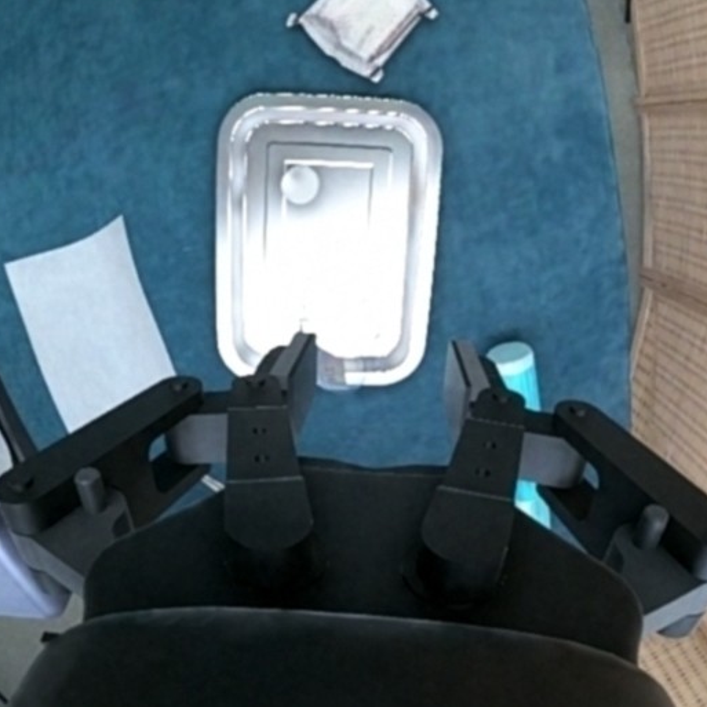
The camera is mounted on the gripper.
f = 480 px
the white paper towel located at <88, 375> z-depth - 459 mm
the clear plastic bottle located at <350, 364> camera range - 348 mm
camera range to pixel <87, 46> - 332 mm
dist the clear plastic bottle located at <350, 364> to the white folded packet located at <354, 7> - 289 mm
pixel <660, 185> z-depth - 1045 mm
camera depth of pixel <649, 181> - 1079 mm
